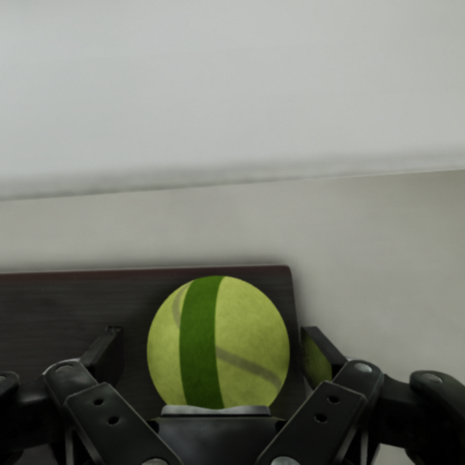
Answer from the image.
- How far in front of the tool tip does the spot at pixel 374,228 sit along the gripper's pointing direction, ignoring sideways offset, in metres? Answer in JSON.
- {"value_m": 0.042}
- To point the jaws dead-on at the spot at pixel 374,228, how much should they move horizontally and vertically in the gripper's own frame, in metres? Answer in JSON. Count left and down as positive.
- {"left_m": -0.105, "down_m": -0.052}
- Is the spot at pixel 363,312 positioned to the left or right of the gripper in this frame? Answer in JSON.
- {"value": "right"}
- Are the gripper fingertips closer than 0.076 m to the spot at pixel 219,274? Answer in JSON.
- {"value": true}
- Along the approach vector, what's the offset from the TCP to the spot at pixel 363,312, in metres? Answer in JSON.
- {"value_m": 0.021}
